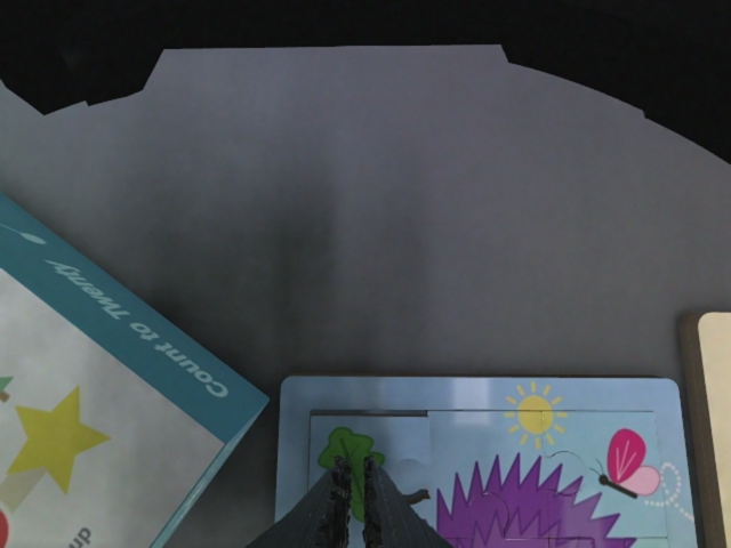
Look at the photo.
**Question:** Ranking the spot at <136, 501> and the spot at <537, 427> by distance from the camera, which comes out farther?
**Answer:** The spot at <537, 427>

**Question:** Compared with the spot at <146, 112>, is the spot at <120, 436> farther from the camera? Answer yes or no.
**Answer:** No

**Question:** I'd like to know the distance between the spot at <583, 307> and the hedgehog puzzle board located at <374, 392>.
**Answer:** Around 0.088 m

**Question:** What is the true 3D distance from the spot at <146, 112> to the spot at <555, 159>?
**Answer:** Around 0.171 m

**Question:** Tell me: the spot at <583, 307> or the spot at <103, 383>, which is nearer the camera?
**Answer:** The spot at <103, 383>

